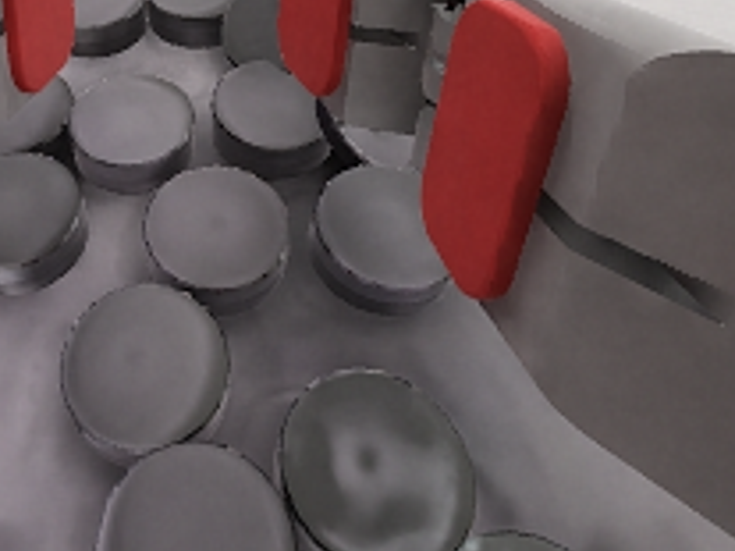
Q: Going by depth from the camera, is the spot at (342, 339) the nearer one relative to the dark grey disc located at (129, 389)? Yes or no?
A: no
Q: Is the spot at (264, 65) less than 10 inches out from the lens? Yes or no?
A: yes
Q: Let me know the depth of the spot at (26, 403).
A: Somewhere near 5.1 inches.
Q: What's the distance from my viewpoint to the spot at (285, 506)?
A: Roughly 4.9 inches from the viewpoint.
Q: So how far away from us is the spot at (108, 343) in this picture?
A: About 5.0 inches from the camera.
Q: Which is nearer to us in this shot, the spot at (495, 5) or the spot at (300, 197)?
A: The spot at (495, 5), it seems.
